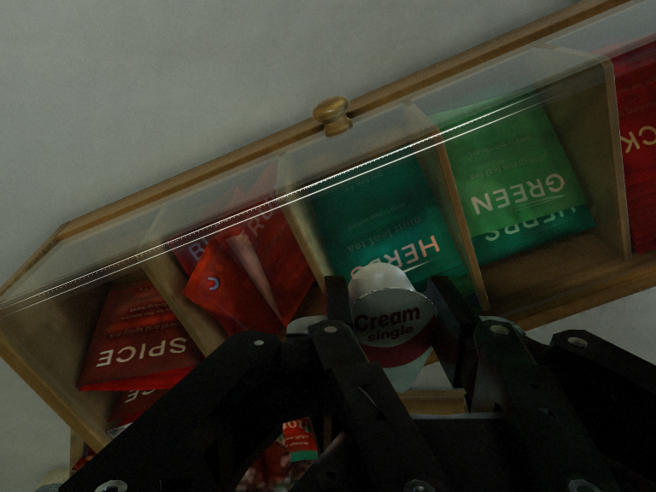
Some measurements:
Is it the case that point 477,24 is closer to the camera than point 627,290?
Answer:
No.
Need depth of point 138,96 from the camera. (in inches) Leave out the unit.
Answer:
10.1
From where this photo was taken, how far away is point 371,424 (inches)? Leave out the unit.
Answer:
3.3
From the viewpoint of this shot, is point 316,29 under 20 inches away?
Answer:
Yes.
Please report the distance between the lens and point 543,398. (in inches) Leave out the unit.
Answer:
3.6
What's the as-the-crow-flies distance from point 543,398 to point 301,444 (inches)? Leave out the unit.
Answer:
9.7
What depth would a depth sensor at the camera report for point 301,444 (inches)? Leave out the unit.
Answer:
12.1
